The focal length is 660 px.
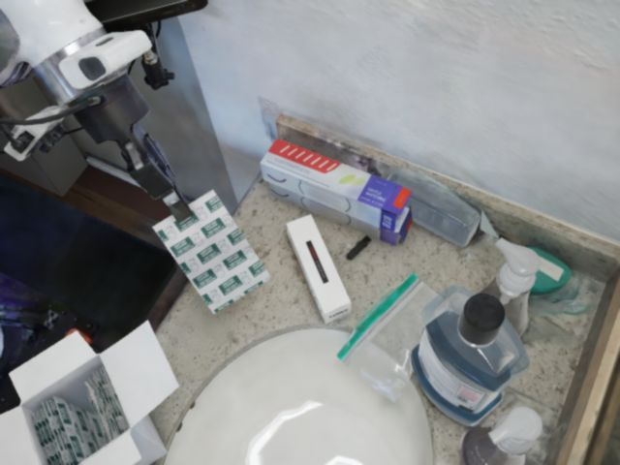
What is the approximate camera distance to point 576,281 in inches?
37.33

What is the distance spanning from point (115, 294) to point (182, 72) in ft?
1.854

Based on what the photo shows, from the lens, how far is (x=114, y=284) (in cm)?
107.3

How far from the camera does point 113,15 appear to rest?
0.725 m

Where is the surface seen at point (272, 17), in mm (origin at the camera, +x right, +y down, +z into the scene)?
(-49, -283, 864)

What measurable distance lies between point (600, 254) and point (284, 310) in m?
0.449

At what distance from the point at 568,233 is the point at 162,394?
577 millimetres

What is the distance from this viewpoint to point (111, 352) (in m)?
0.777

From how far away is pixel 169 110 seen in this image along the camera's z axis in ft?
5.225

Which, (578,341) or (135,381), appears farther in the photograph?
(578,341)

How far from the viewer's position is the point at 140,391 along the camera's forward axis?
74.7cm

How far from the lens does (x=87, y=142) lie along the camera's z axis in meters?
2.046

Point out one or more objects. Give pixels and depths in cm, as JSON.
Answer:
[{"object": "blue mouthwash bottle", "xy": [462, 393], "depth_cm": 77.2}, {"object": "toothpaste box", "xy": [294, 161], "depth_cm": 96.9}, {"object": "clear plastic container", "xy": [446, 203], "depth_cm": 95.1}, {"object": "small white box", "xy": [320, 263], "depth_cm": 94.2}]

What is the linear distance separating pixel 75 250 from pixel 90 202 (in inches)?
40.53

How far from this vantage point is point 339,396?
1010 mm

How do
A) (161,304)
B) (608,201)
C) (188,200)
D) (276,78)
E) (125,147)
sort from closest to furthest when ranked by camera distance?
(125,147)
(608,201)
(276,78)
(161,304)
(188,200)

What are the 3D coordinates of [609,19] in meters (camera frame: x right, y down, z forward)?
(0.286, -0.203, 0.626)

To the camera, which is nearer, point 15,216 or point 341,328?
point 341,328
